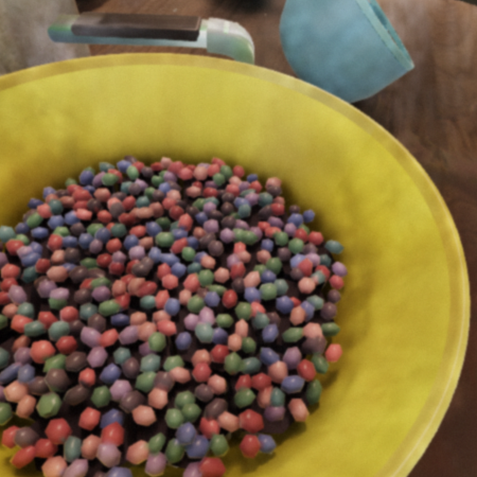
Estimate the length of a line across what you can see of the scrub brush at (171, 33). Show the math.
Physical size ≈ 9.8 cm
Edge pixels: (54, 20), (253, 43)
Size in the image = √((253 - 54)² + (43 - 20)²) = 200 px
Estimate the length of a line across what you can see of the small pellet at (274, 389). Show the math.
Physical size ≈ 3.0 cm
Edge pixels: (259, 450), (284, 354)
Size in the image = √((284 - 259)² + (450 - 354)²) = 99 px
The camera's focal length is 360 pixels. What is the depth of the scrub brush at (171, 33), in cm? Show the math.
Distance = focal length × physical size / size in the image = 360 × 9.8 / 200 = 17.6 cm
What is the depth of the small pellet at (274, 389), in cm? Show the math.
Distance = focal length × physical size / size in the image = 360 × 3.0 / 99 = 10.9 cm
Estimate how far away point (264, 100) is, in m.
0.149
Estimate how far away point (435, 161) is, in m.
0.225
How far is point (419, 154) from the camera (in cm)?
22.8
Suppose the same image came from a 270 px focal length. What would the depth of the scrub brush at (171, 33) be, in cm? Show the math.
Distance = focal length × physical size / size in the image = 270 × 9.8 / 200 = 13.2 cm
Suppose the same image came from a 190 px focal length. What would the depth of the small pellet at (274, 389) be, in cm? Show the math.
Distance = focal length × physical size / size in the image = 190 × 3.0 / 99 = 5.8 cm
